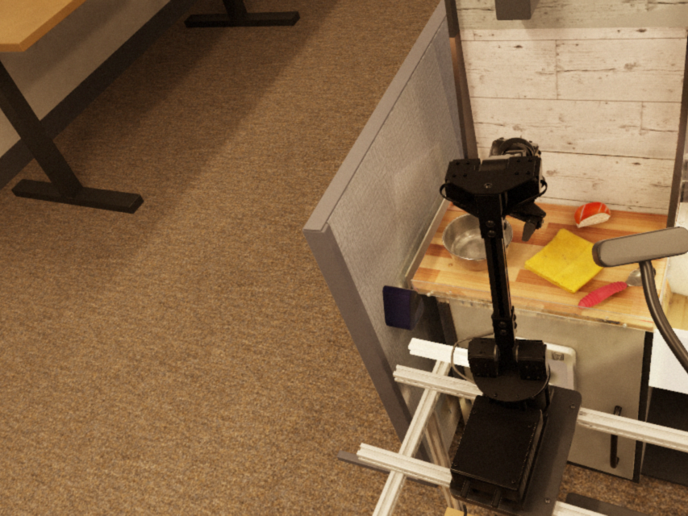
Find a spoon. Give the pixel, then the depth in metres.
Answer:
(598,295), 1.098 metres

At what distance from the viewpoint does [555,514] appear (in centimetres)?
89.4

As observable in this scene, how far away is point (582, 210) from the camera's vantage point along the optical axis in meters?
1.207

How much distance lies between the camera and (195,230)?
236.0 cm

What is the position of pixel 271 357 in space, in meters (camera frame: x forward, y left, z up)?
(1.887, 0.197, -0.270)

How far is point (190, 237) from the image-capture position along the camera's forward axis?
2339mm

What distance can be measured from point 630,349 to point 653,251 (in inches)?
18.84

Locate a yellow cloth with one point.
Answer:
(562, 257)

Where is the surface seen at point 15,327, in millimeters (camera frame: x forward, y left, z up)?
(2235, 1062, -226)

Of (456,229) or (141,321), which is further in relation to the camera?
(141,321)

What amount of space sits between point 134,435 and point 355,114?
140.7 cm

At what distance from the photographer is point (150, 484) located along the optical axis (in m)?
1.699

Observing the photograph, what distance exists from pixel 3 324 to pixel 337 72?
158.2 centimetres

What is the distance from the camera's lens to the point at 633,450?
1322 mm

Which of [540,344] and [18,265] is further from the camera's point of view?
[18,265]

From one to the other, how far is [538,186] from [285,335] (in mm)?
1269

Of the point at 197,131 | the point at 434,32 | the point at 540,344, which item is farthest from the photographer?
the point at 197,131

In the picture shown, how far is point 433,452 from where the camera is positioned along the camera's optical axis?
1167mm

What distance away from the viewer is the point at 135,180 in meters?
2.671
